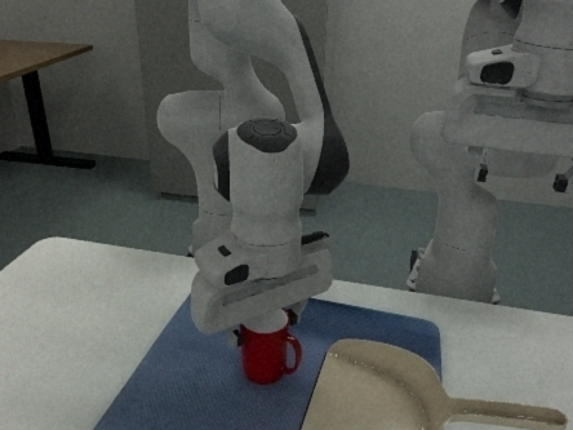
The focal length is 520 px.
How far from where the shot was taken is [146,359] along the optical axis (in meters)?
0.773

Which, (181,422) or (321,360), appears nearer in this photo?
(181,422)

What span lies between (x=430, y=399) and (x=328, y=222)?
1.987 metres

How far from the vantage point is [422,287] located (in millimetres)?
1089

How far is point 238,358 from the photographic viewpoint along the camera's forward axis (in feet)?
2.562

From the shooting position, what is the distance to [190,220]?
265.5cm

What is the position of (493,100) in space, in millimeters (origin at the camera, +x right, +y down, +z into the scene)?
(227, -127, 579)

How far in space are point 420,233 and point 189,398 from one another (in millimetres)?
2054

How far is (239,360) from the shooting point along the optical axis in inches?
30.56

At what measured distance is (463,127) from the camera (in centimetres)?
60.1

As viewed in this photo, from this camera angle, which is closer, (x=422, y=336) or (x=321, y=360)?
(x=321, y=360)

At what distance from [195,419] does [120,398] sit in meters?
0.110

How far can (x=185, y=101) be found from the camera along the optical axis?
100.1cm

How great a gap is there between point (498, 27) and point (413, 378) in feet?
2.089

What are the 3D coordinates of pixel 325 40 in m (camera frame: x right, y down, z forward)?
(0.174, -0.775, 2.310)

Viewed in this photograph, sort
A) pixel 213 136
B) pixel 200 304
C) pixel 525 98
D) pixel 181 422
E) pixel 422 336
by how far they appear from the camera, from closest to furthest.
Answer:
pixel 525 98 < pixel 200 304 < pixel 181 422 < pixel 422 336 < pixel 213 136

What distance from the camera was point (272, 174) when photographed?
572mm
